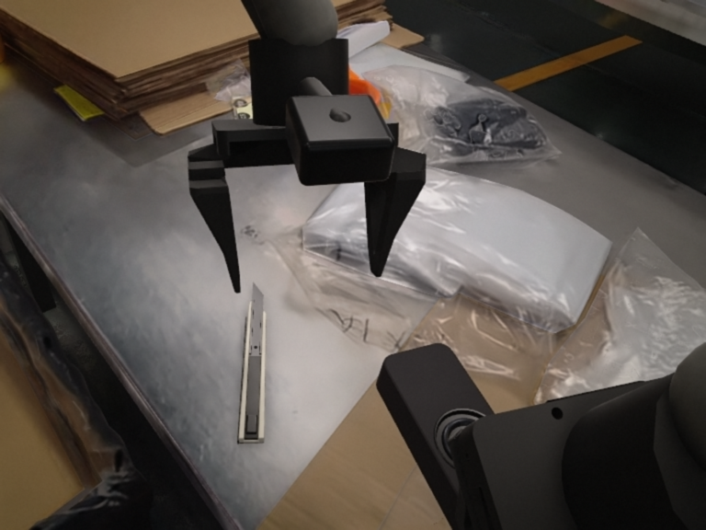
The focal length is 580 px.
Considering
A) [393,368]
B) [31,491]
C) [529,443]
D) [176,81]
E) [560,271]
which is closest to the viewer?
[529,443]

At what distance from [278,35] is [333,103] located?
0.221ft

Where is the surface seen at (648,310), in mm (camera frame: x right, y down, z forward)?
(269, 41, 530)

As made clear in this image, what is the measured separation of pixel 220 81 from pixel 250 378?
478 millimetres

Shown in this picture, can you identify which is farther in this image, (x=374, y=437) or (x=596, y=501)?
(x=374, y=437)

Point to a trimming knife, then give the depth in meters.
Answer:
[253, 426], 0.441 meters

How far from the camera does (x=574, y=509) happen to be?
0.569ft

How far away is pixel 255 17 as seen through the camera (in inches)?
12.92

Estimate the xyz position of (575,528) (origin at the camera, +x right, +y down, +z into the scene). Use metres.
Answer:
(0.067, 0.079, 0.174)

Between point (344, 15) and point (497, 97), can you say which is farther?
point (344, 15)

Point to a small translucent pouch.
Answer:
(238, 89)

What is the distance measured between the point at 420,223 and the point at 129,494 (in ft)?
1.210

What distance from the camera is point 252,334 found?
0.508 meters

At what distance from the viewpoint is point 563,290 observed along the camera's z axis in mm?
566

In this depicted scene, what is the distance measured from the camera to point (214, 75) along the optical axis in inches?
30.89

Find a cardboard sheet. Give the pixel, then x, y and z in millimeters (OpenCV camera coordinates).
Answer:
(184,122), at (-216, -182, 746)

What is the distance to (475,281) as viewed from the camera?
1.879ft

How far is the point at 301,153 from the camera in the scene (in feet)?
0.797

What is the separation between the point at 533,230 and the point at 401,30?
0.586 m

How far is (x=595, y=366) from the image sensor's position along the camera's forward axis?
1.648 feet
